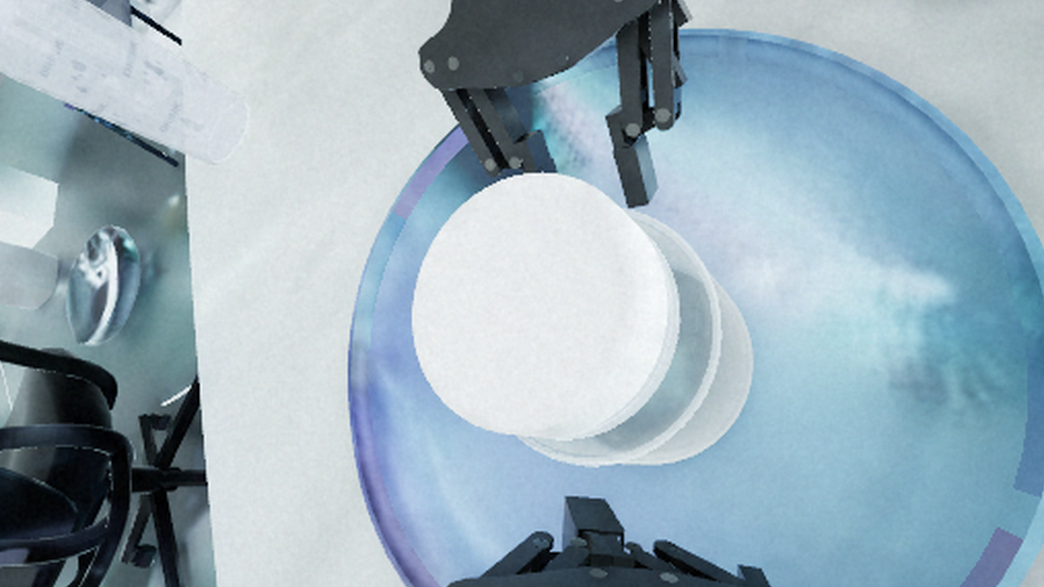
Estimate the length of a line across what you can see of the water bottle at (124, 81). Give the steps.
Real span ≈ 6.6 cm
Edge pixels: (106, 119), (147, 37)
Span in pixels = √((147 − 106)² + (119 − 37)²) = 92 px
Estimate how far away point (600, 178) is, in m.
0.261
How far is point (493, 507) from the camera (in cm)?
24.5
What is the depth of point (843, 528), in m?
0.173
